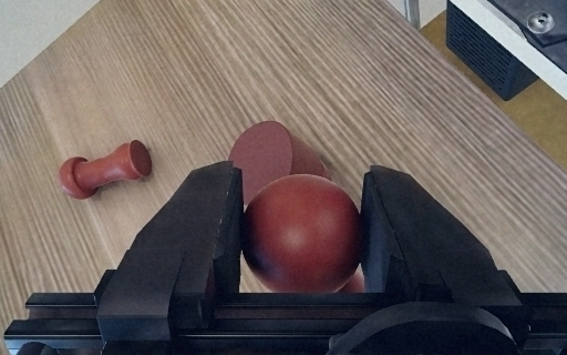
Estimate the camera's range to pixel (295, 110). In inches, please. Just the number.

10.2

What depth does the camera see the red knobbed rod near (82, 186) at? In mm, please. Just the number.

275

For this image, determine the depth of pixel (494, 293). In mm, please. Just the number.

67

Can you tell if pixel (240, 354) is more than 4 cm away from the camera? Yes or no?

yes

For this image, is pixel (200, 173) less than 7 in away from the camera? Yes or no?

yes

